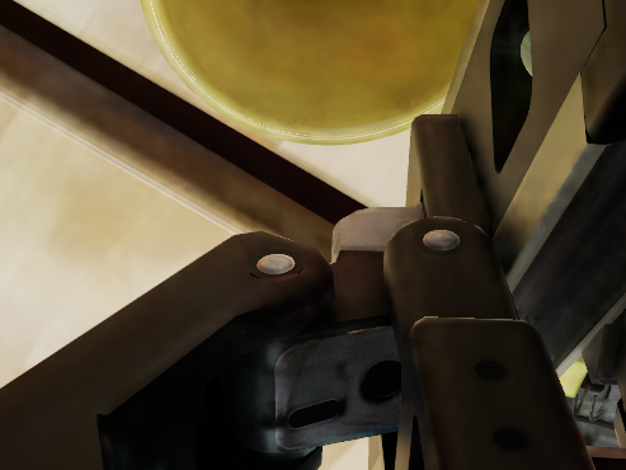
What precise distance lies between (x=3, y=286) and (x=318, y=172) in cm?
12.6

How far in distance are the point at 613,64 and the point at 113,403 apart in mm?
50

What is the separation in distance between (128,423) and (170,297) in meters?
0.02

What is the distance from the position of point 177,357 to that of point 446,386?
0.03 metres

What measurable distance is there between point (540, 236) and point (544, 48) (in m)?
0.02

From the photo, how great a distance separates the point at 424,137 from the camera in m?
0.15

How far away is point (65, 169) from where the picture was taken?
38.7cm

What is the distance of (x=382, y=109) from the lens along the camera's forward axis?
272 millimetres

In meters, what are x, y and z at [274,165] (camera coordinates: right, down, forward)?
(-0.017, -0.030, 0.485)

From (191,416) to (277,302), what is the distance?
15mm

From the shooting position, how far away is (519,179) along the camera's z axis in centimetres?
11.9

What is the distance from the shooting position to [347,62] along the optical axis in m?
0.30

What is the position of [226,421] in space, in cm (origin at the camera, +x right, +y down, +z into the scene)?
(-1.0, 2.1, 12.5)

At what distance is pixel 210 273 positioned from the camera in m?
0.12

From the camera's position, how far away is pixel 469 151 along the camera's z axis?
14.9 centimetres

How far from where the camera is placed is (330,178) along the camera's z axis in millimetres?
393

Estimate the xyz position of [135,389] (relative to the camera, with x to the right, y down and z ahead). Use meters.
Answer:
(-0.015, 0.013, 0.097)

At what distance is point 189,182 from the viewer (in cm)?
39.8
